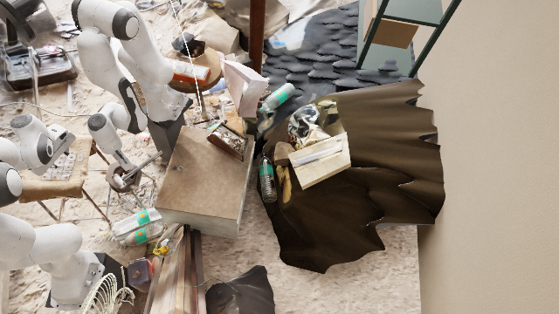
How much farther the bottle at (284, 94) is than the plastic container at (144, 268) from the camera: 1.7 feet.
The actual distance between pixel (151, 96) and the plastic container at (144, 268) is close to 2.6 feet.
The camera is separated from pixel (4, 267) by 3.4 feet.
In terms of distance to the camera, between pixel (151, 96) and pixel (68, 36) the larger belongs to pixel (68, 36).
Between pixel (44, 255) and the stool at (34, 186), the object deeper in the scene is the stool at (34, 186).
Judging by eye, pixel (482, 112) is 5.3 feet from the camera.
Judging by eye, pixel (448, 219) is 5.7 feet from the camera.
